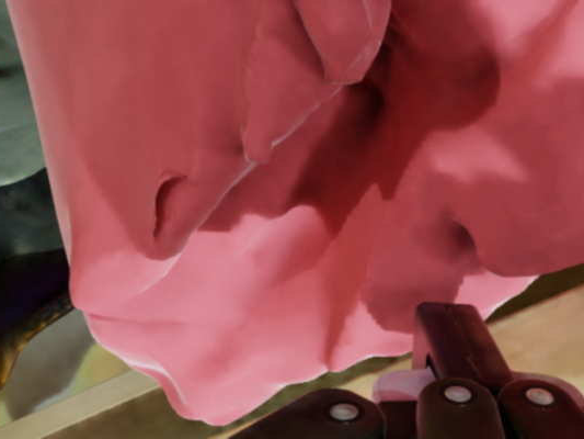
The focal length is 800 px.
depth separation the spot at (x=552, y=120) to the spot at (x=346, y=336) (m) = 0.041
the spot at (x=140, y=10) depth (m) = 0.147
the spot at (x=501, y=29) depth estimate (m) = 0.144
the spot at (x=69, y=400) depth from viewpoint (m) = 0.494
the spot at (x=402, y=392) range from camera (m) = 0.135
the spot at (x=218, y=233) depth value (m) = 0.179
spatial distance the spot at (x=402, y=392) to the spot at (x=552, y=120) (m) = 0.055
